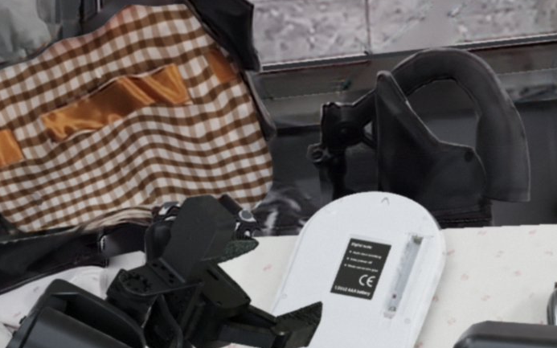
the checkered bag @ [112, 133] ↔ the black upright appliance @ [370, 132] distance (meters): 0.34
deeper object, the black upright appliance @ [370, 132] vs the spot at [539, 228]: black upright appliance @ [370, 132]
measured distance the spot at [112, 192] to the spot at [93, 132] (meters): 0.09
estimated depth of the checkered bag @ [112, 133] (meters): 3.70
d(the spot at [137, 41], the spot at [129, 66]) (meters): 0.03
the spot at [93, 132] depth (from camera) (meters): 3.70
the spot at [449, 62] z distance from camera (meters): 3.57
